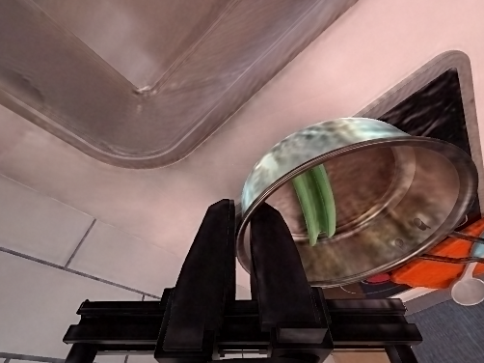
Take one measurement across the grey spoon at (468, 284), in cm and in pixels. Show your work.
True span ≈ 3.8 cm
Edges: (449, 292), (480, 280)
Span in the image = √((480 - 449)² + (292 - 280)²) = 33 px
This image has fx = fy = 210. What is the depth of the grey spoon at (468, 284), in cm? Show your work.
Depth = focal length × true span / span in the image = 210 × 3.8 / 33 = 24.2 cm
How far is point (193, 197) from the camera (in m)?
0.144
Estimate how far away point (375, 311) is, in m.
0.062
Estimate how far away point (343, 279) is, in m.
0.118
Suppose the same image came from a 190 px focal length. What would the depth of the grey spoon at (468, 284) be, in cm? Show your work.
Depth = focal length × true span / span in the image = 190 × 3.8 / 33 = 21.9 cm
